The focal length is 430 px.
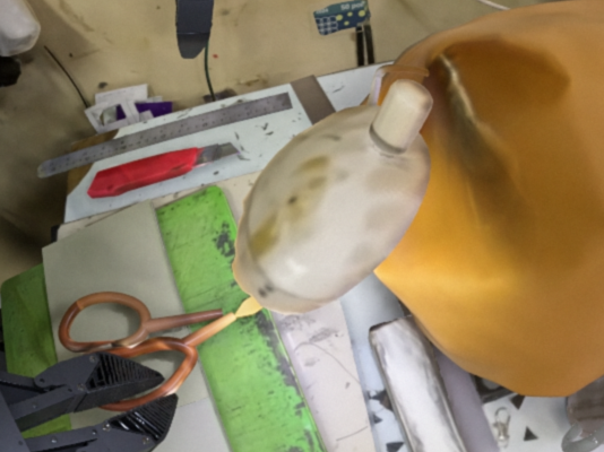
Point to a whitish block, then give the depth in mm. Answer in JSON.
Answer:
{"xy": [436, 424], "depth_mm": 268}

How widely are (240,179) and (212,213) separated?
0.051 meters

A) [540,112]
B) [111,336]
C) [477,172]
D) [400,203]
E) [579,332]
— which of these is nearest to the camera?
[400,203]

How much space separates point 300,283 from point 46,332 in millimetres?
371

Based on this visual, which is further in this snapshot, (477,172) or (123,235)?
(123,235)

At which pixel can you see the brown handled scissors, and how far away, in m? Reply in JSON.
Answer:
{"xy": [134, 348], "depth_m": 0.277}

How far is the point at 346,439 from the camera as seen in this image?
0.305 meters

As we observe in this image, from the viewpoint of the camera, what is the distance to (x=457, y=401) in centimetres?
31.5

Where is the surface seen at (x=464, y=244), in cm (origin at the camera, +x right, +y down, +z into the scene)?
(7.1, 0.9, 18.0)

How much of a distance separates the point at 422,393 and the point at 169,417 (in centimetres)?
16.9

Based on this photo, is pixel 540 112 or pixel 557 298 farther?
pixel 557 298

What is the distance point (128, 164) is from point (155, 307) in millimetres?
175

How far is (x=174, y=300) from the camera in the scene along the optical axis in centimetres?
34.3

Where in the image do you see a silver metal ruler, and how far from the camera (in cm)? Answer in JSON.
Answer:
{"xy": [80, 155], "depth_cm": 46.7}

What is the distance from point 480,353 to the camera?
0.201 metres

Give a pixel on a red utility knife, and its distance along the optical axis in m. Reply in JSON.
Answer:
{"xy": [158, 171], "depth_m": 0.425}

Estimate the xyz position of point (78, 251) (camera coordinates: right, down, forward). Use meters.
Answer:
(-0.212, 0.027, 0.374)

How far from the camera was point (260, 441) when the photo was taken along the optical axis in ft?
0.973

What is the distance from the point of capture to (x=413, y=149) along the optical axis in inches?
3.84

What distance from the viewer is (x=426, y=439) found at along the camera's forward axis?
26.4 cm

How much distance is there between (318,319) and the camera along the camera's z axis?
0.349 metres
